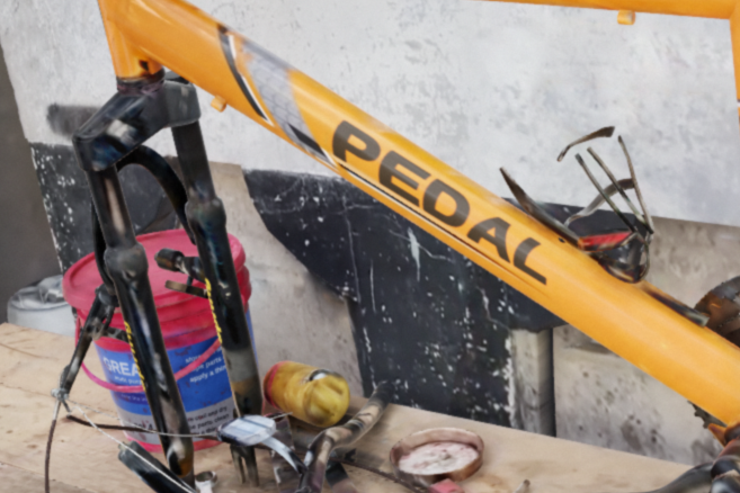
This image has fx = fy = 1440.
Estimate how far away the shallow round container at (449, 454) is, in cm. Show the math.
True size ≈ 9.9 cm
Edge pixels: (391, 462), (482, 451)
Apparent size = √((482 - 391)² + (462 - 451)²) = 92 px
Depth = focal length · true size / apparent size = 1440 · 9.9 / 92 = 155.0 cm
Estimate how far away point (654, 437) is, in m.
1.60
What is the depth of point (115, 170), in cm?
125.7
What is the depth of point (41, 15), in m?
1.85
